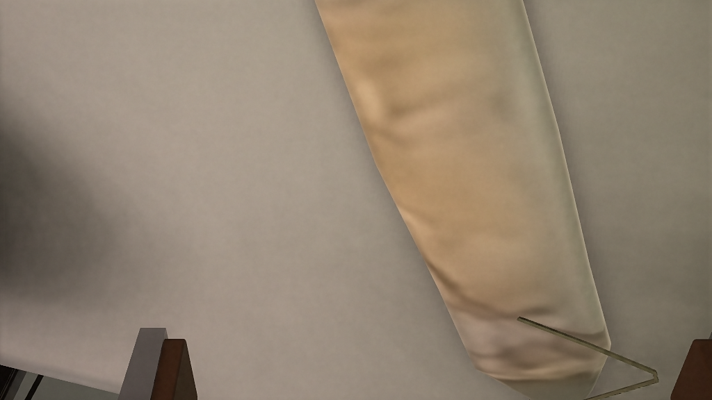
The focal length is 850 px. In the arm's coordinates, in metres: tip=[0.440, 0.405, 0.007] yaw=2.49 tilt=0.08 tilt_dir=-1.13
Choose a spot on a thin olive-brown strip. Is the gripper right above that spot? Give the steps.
Thin olive-brown strip: at (553, 330)
Where the gripper would land: (436, 215)
Error right in the picture ~ 0.026 m
Error up in the picture ~ -0.031 m
Picture right, in the arm's axes = (cos(yaw), sin(yaw)) = (cos(2.49), sin(2.49)) = (-0.795, 0.606)
Picture up, in the arm's axes = (-sin(yaw), cos(yaw)) = (-0.606, -0.795)
Move = error right * picture right + error up * picture up = 0.026 * (-0.795, 0.606) + (-0.031) * (-0.606, -0.795) = (-0.002, 0.040) m
New position = tip + move = (0.440, 0.405) + (-0.002, 0.040) = (0.438, 0.445) m
Distance to move = sqrt((-0.002)**2 + 0.040**2) = 0.040 m
Lined up (within 0.02 m)? 0.040 >= 0.02, so no
